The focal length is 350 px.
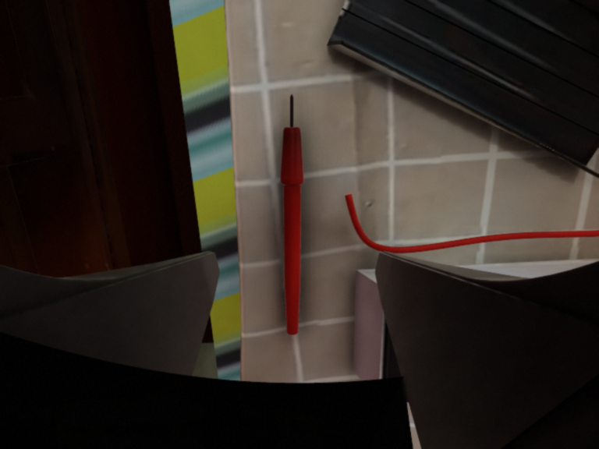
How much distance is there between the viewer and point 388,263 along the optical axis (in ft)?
0.371

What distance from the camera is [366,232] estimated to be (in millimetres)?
164

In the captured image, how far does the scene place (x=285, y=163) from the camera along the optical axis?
0.144 m

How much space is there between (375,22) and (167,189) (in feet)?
1.564

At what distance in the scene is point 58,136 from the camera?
0.916 ft

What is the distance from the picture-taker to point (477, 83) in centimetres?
14.2

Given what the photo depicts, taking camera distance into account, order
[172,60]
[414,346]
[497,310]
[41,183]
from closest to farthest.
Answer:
[497,310]
[414,346]
[41,183]
[172,60]

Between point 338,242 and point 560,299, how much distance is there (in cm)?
12.3

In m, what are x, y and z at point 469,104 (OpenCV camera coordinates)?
(0.071, -0.050, 0.145)

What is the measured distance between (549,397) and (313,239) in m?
0.123

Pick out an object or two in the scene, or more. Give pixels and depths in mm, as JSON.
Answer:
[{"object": "red test probe", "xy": [293, 151], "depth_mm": 142}]

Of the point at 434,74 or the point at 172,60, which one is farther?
the point at 172,60

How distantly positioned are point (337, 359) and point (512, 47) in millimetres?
164

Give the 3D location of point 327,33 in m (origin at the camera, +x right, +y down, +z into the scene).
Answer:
(0.011, -0.075, 0.138)

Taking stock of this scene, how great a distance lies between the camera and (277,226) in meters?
0.162

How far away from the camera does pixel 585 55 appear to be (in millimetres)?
140

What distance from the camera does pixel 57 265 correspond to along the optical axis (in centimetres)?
33.7

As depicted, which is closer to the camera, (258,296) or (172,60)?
(258,296)
